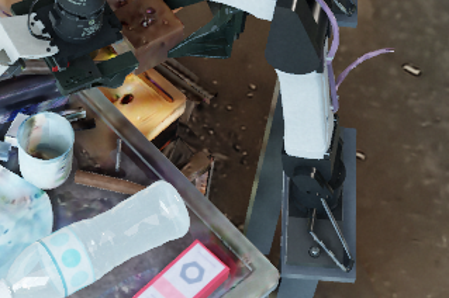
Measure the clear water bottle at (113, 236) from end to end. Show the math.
True size ≈ 23.8 cm
Opposite edges: (8, 289), (183, 202)
Apparent size = √((183 - 8)² + (289 - 202)²) = 195 px
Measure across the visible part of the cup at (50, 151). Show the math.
True size ≈ 6.7 cm
Opposite edges: (18, 151), (72, 151)
Apparent size = 72 - 18 = 54 px
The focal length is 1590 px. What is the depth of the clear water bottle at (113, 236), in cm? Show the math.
Depth = focal length · true size / apparent size = 1590 · 23.8 / 195 = 194.1 cm
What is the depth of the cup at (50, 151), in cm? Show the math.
Depth = focal length · true size / apparent size = 1590 · 6.7 / 54 = 197.3 cm
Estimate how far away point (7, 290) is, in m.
1.913
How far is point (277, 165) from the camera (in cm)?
278.5
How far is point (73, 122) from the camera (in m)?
2.102
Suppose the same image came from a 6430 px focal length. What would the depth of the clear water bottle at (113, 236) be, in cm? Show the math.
Depth = focal length · true size / apparent size = 6430 · 23.8 / 195 = 784.8 cm
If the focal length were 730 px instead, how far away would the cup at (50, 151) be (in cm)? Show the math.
Depth = focal length · true size / apparent size = 730 · 6.7 / 54 = 90.6 cm
